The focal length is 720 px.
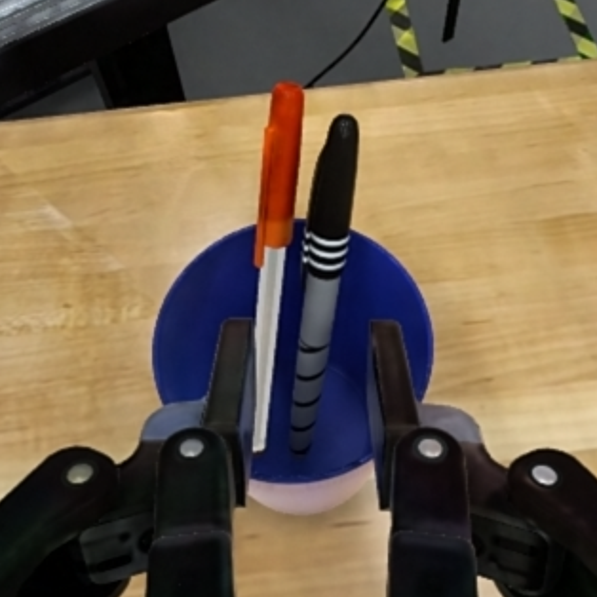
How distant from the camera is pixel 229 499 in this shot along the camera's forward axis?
12.1 centimetres

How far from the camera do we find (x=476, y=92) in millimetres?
369

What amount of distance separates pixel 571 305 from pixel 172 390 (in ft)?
0.609

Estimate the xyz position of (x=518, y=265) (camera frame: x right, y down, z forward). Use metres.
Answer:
(0.099, -0.016, 0.323)

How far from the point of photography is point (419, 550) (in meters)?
0.107

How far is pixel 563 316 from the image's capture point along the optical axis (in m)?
0.311

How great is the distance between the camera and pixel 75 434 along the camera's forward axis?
0.297 m

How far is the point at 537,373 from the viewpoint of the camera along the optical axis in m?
0.301

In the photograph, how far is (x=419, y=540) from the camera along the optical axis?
10.8 cm

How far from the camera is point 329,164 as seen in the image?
0.655 feet

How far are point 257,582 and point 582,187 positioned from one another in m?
0.226

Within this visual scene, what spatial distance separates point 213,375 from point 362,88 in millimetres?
262

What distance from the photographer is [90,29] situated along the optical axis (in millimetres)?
476

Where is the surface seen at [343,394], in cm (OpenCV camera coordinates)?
(1.8, 3.7, 29.5)

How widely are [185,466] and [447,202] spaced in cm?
24.3

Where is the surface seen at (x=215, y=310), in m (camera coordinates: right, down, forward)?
(-0.028, 0.003, 0.247)
